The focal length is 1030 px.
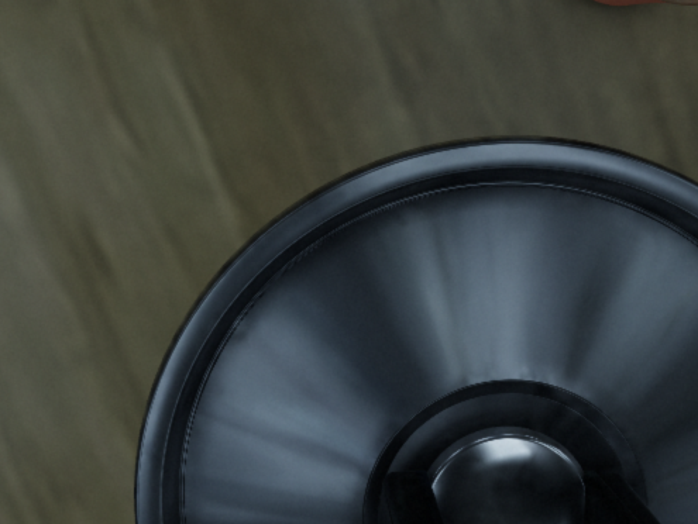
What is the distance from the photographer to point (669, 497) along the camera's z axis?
168 millimetres

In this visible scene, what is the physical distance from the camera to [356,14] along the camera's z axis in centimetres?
26.7

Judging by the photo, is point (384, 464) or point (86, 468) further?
point (86, 468)

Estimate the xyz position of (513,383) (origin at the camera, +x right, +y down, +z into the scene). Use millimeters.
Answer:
(26, 19, 162)

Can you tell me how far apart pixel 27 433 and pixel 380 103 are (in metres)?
0.132

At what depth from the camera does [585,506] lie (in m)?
0.161

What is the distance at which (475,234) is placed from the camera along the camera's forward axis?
0.163 m

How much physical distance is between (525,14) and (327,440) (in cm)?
14.9

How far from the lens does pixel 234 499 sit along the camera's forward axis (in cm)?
16.8

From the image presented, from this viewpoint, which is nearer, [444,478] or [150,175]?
[444,478]

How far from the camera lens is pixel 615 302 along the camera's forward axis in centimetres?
16.4

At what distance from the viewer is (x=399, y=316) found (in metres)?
0.162

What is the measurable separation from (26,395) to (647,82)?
0.186 m

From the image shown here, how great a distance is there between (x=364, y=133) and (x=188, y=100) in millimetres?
47

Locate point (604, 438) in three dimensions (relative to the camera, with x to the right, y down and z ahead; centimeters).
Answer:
(4.1, 2.8, 16.6)

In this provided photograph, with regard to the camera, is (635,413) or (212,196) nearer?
(635,413)

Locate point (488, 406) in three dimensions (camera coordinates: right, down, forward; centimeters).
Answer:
(2.2, 2.3, 16.4)

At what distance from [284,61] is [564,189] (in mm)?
123

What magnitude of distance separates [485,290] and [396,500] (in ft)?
0.117

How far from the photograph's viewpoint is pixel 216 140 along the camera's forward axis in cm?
27.0

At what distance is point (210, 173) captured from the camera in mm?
271
